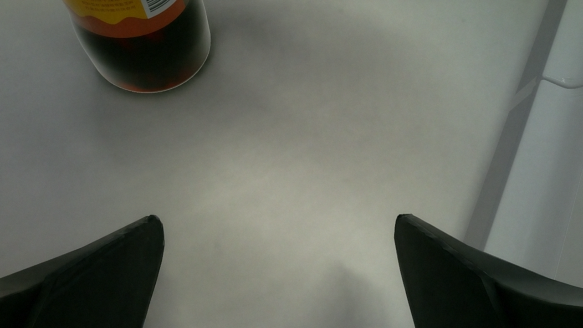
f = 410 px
Please report the distance between the fingertips and the point at <482, 56>.
17.7cm
What's the along-axis gap between the gripper tips and the point at <447, 231>?
2.8cm
How far must the arm move sideways so the gripper is aligned with the point at <466, 130>?
right: 10.1cm
